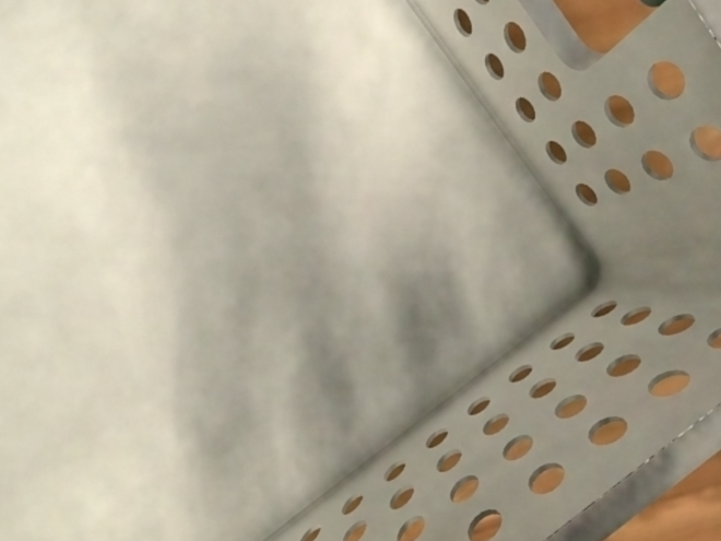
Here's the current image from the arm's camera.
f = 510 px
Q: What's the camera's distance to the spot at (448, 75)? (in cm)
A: 16.1 centimetres
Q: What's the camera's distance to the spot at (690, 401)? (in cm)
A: 8.6 centimetres
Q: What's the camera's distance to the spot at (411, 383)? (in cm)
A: 15.9 centimetres
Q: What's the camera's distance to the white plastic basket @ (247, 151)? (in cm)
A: 16.0 centimetres
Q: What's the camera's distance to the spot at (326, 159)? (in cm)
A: 16.0 centimetres
